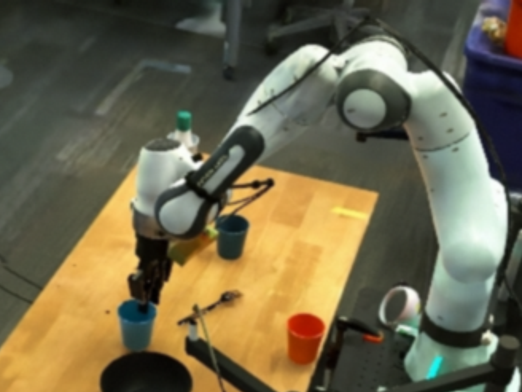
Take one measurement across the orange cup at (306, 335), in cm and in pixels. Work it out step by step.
True size ≈ 10.6 cm
Edge pixels: (306, 312), (306, 364)
Size in the image = 364 - 312 = 52 px
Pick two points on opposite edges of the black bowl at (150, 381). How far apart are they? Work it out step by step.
True size ≈ 17.1 cm
Edge pixels: (100, 388), (192, 388)
Size in the image = 192 - 100 = 92 px
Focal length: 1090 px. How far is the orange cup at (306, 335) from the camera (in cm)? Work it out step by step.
Depth = focal length * true size / size in the image = 1090 * 10.6 / 52 = 222.2 cm
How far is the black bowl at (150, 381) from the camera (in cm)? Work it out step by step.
Depth = focal length * true size / size in the image = 1090 * 17.1 / 92 = 202.6 cm
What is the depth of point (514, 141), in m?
3.144
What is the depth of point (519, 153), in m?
3.164
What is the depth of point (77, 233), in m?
3.740
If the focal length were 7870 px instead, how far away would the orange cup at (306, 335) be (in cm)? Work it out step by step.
Depth = focal length * true size / size in the image = 7870 * 10.6 / 52 = 1604.3 cm
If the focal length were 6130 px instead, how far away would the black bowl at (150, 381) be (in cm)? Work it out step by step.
Depth = focal length * true size / size in the image = 6130 * 17.1 / 92 = 1139.4 cm
